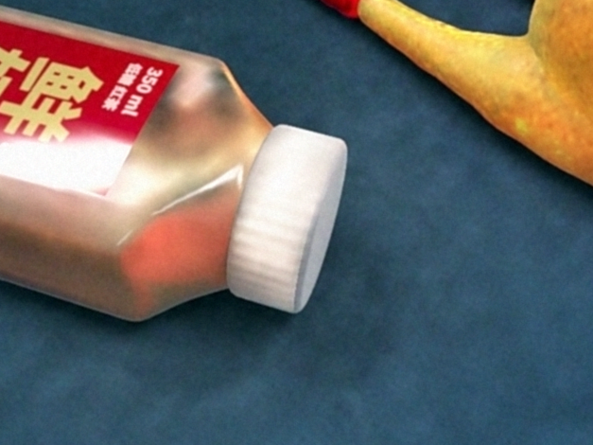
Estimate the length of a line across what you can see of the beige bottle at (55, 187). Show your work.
True size ≈ 6.4 cm
Endpoints: (31, 289), (94, 28)
Apparent size = √((94 − 31)² + (289 − 28)²) = 268 px
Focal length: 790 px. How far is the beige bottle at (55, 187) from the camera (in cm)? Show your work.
Distance = focal length × true size / apparent size = 790 × 6.4 / 268 = 18.9 cm
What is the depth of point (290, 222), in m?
0.16
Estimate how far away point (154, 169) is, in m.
0.17
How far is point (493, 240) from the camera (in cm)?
20.3
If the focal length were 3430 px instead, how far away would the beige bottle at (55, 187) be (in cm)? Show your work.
Distance = focal length × true size / apparent size = 3430 × 6.4 / 268 = 81.9 cm
